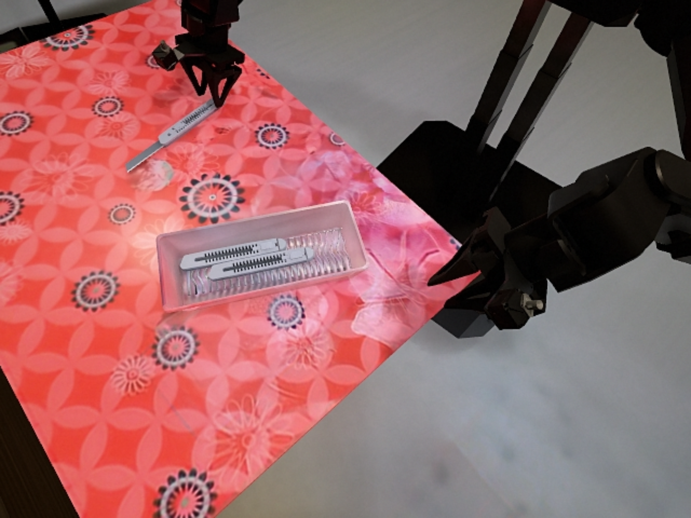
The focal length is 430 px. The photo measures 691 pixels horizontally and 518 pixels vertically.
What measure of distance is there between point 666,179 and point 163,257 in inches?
22.54

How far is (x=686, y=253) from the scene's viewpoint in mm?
470

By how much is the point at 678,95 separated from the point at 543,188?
2.934ft

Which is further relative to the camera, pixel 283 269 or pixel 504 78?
pixel 504 78

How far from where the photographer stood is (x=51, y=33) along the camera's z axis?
1998 mm

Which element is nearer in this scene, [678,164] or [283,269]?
[678,164]

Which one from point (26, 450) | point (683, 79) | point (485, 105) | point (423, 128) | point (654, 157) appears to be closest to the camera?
point (654, 157)

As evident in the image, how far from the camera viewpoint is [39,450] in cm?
91.5

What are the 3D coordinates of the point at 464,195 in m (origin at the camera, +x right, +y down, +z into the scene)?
(0.396, -0.210, 1.423)

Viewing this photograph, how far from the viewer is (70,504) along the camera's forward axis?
0.884 metres

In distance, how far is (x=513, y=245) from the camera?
40.6 cm

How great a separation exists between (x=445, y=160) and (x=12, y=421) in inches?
54.47

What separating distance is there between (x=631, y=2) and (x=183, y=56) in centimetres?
68.4

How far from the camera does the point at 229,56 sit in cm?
70.9

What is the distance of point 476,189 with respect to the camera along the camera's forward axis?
1262 millimetres

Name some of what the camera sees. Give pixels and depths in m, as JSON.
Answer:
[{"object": "translucent plastic tray", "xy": [278, 226], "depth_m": 0.641}, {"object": "gray utility knife", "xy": [174, 131], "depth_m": 0.753}]

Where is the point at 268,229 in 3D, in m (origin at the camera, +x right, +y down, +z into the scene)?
(-0.115, -0.044, 0.640)

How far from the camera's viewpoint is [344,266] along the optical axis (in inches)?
25.32
